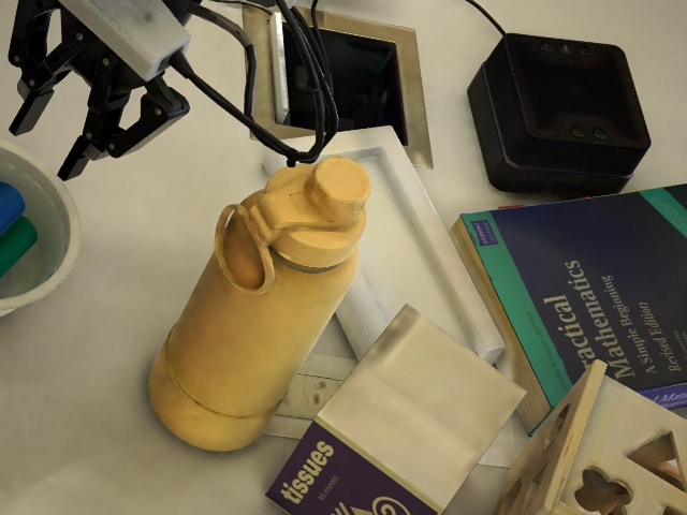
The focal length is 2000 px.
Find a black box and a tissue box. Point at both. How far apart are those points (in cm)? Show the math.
Black box: pixel (522, 109), depth ≈ 164.1 cm
Tissue box: pixel (435, 403), depth ≈ 137.5 cm
Gap across the image ≈ 23.7 cm
Depth gap = 164.1 − 137.5 = 26.6 cm
Total distance = √(gap across the image² + depth gap²) = √(23.7² + 26.6²) = 35.6 cm
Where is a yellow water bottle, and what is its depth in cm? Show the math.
Location: (236, 344)
Opposite edges: (191, 295), (304, 361)
Size in pixels = √((304 − 191)² + (361 − 295)²) = 131 px
True size ≈ 8.9 cm
Depth = focal length × true size / size in pixels = 2000 × 8.9 / 131 = 135.9 cm
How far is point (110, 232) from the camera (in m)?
1.510
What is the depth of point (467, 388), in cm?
139.3
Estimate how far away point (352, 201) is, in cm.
125.8
